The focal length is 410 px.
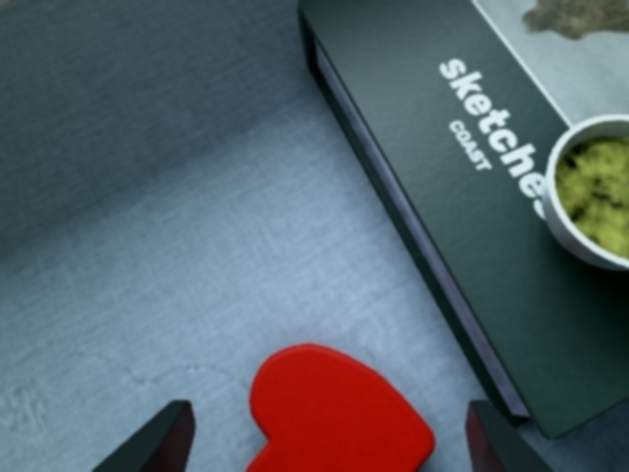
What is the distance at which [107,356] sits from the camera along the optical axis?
0.489ft

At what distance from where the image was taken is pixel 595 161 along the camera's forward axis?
9.8 cm

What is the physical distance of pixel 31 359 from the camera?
0.152 metres

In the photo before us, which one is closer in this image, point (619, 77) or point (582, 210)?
point (582, 210)

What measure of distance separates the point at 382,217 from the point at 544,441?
3.60 inches

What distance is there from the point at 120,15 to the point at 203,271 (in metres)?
0.136

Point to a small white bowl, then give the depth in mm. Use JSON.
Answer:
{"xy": [611, 207], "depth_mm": 94}

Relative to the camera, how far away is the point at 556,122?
125 millimetres

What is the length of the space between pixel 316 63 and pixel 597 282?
136 millimetres

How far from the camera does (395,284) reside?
146 millimetres

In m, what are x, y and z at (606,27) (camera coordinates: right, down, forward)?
(0.103, -0.073, 0.136)

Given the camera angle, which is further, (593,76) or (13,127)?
(13,127)

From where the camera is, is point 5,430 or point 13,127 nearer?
point 5,430

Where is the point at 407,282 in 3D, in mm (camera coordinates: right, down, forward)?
(33, 17, 146)

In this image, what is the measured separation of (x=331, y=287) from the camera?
0.487ft

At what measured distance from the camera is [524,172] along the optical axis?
12.0 cm

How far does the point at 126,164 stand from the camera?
175 millimetres

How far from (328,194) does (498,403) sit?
94 mm
